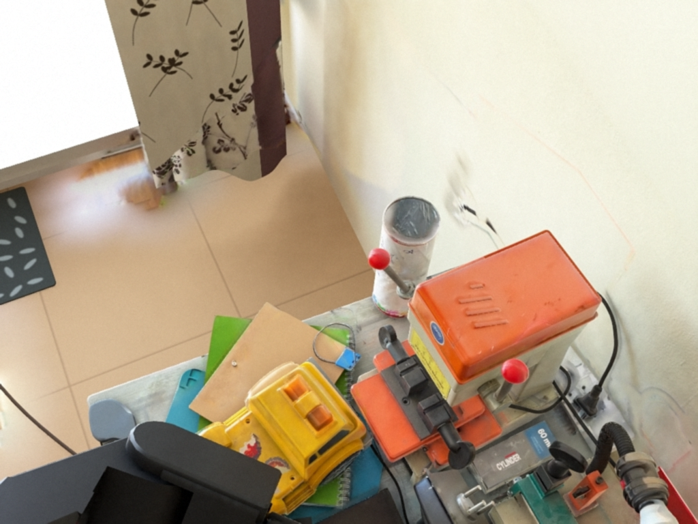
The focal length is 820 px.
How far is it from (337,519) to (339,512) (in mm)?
10

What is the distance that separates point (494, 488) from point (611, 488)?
15.2cm

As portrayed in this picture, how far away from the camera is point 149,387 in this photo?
3.863ft

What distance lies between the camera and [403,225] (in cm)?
108.3

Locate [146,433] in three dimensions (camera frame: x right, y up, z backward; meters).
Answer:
(-0.214, -0.182, -0.865)

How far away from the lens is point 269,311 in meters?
1.209

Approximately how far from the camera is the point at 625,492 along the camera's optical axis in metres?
0.886

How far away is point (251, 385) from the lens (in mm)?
1147

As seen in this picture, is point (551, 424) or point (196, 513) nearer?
point (196, 513)

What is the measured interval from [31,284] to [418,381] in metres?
1.426

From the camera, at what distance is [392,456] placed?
1.049 metres

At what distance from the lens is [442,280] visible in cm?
92.7

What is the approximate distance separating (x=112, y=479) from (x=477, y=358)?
399 mm

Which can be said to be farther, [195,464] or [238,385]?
[238,385]

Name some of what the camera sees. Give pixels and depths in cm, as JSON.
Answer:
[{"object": "blue-grey rounded slab", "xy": [101, 413], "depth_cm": 114.4}, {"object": "orange-topped machine", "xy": [524, 326], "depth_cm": 90.2}, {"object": "blue tag", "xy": [348, 364], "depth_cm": 116.5}]

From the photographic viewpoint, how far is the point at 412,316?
967mm

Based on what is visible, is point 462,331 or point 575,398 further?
point 575,398

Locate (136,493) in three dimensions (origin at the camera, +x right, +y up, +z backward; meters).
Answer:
(-0.216, -0.235, -0.829)
